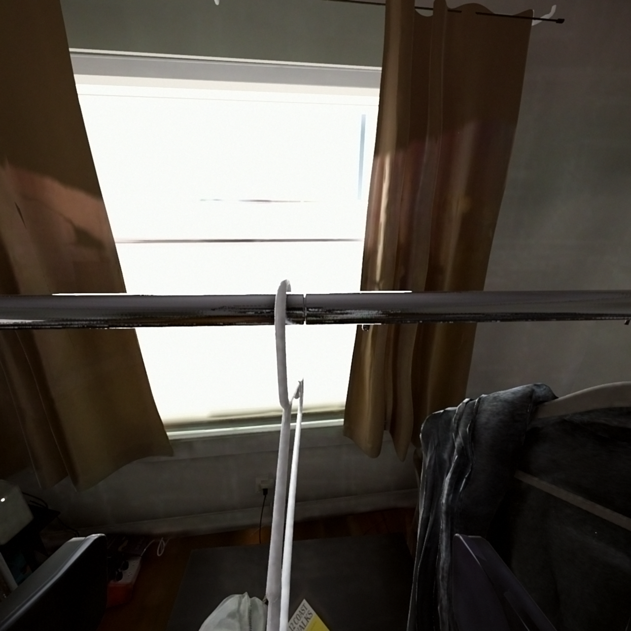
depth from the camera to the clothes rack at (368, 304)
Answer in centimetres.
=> Roughly 17.8 centimetres.
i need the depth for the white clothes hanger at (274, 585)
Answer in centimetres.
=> Roughly 13.3 centimetres.
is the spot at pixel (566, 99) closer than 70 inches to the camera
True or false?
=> True.
